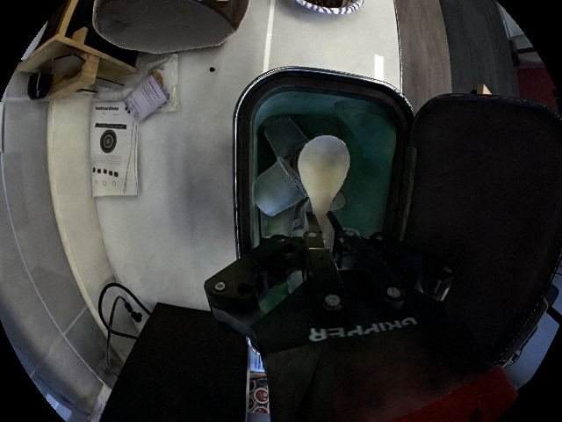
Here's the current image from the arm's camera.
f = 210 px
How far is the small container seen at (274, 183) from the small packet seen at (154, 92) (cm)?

Straight line: 27.1cm.

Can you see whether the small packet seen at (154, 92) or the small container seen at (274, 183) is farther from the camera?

It would be the small packet.

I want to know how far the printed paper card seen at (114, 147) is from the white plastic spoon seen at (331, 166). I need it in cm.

Just about 37.7cm.

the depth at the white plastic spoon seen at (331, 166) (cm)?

14.6cm, roughly.

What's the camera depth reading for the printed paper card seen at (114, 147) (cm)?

I'd say 28.1cm.

